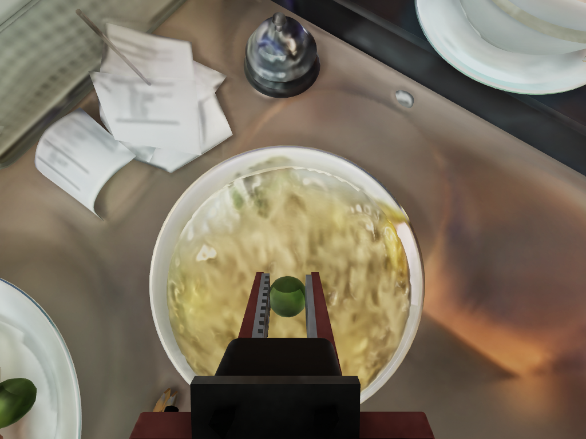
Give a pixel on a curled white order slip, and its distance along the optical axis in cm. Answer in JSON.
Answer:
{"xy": [72, 139], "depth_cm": 25.6}

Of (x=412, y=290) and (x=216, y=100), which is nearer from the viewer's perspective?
(x=412, y=290)

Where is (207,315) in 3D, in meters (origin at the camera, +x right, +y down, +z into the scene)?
(-0.060, 0.067, 0.188)

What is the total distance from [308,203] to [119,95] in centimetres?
21.6

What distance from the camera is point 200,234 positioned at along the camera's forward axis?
0.672 feet

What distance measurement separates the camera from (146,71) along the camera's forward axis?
271 millimetres

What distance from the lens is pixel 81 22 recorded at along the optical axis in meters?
0.239

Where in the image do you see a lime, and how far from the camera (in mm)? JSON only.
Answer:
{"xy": [286, 296], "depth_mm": 135}

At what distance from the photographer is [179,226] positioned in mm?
230

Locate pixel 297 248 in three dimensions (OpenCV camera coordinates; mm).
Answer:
(3, 20, 188)

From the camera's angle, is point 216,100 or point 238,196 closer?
point 238,196

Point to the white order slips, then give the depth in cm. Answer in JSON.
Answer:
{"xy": [176, 92], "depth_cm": 26.7}

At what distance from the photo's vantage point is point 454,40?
262 mm

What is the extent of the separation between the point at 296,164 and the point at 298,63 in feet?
0.366

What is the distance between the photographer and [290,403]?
0.043m

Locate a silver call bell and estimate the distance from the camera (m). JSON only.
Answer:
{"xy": [280, 72], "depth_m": 0.273}

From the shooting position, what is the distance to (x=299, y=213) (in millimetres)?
200

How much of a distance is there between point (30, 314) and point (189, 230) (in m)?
0.139

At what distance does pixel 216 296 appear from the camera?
18.8 centimetres

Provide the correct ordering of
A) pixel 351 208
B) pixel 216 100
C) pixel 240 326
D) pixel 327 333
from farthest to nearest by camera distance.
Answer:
pixel 216 100
pixel 351 208
pixel 240 326
pixel 327 333

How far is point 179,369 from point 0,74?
271 mm
